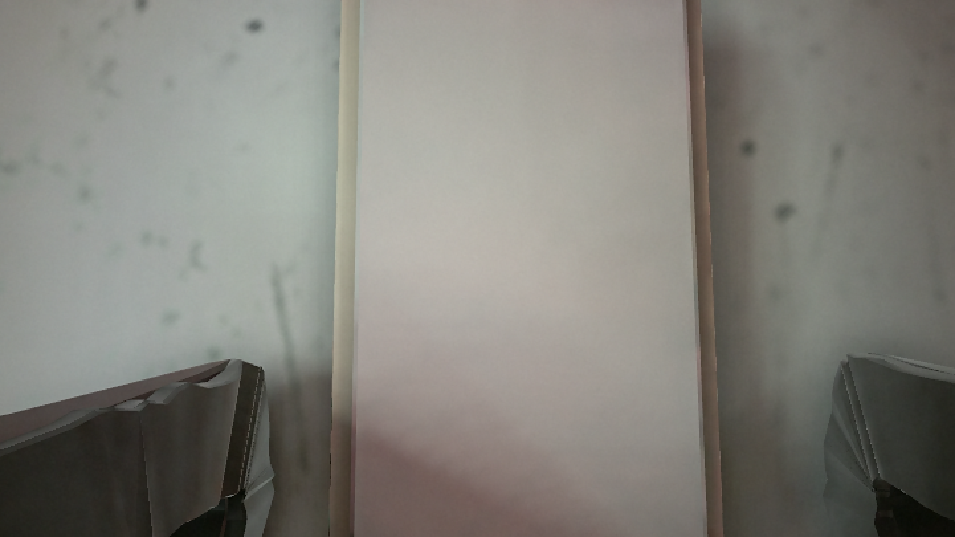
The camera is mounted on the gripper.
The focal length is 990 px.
Q1. what sideways move puts the gripper in line with point (270, 88)? I need it in inches. Leave out the unit. Use signs: + is left.
A1. +1

Q2. I'd like the distance from the camera to point (270, 88). I need it in inches. Leave out the unit.
A2. 4

Q3. Follow the gripper's pointing line: does it get within 0.8 inches of point (836, 243)? Reply YES or NO.
A3. NO

Q4. Tell me how far into the scene point (836, 243) sits, measured from the camera. I need it in inches. Leave out the unit.
A4. 4

Q5. How far ahead along the tool axis is point (231, 88) from the TCP? I need it in inches. Leave out the unit.
A5. 1

